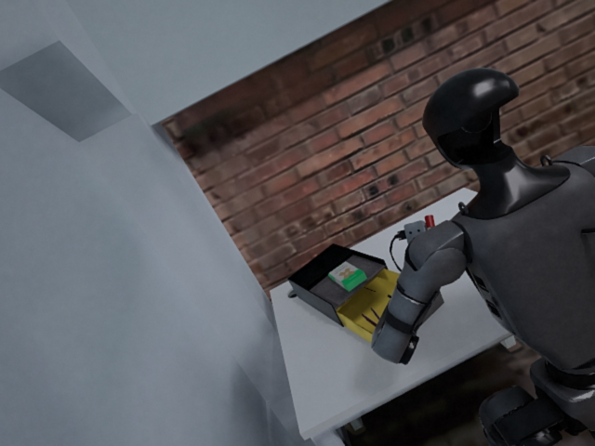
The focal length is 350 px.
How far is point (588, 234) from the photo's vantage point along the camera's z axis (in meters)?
0.499

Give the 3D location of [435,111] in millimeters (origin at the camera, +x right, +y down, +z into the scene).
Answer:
(202, -164, 516)

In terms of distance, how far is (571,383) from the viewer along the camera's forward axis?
599 mm

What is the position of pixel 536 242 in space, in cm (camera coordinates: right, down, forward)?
(33.8, 2.8, 49.8)

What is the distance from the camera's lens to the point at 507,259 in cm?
50.4

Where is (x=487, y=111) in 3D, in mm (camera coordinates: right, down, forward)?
(251, -147, 466)

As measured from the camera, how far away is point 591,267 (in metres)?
0.510

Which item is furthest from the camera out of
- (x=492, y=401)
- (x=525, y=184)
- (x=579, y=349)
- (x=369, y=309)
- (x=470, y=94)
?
(x=369, y=309)

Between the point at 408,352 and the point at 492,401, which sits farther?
the point at 492,401

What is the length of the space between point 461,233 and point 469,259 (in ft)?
0.156

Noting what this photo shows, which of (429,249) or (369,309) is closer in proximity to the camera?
(429,249)

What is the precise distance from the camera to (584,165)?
20.81 inches

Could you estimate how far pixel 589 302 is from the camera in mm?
523

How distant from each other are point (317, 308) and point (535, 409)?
55.9cm

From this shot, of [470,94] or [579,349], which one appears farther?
[579,349]

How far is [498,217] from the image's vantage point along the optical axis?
502 millimetres

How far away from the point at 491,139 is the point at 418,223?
0.284 m

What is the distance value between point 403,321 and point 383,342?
58 mm

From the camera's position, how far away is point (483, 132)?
23.04 inches

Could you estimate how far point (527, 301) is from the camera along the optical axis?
1.702 feet

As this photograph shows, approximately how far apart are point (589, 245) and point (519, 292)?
0.116m

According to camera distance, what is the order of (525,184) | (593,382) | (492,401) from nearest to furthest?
(525,184) < (593,382) < (492,401)

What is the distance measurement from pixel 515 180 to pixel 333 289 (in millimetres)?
600
